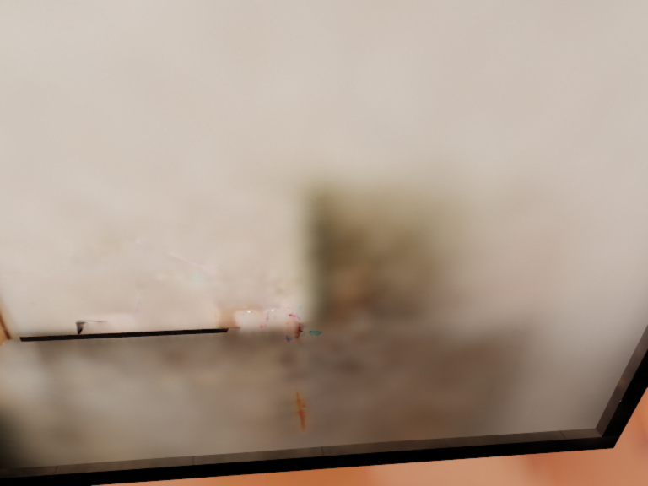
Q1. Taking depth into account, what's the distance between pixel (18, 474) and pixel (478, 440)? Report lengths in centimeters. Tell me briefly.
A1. Between pixel (18, 474) and pixel (478, 440), the distance is 213 cm.

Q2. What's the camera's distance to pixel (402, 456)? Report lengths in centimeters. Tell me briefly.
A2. Pixel (402, 456) lies at roughly 201 cm from the camera.

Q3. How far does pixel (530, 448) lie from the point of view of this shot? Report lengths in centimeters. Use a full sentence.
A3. From where the picture was taken, pixel (530, 448) is about 208 cm away.

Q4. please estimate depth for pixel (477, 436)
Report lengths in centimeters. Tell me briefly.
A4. By my estimate, pixel (477, 436) is 207 cm from the camera.

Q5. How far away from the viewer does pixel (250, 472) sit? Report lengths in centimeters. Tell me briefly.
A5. The depth of pixel (250, 472) is 198 cm.

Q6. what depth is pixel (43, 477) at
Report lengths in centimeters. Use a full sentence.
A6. Seen from the camera, pixel (43, 477) lies at a depth of 186 cm.

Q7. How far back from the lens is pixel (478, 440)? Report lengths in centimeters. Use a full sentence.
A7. The estimated depth of pixel (478, 440) from the camera is 205 cm.

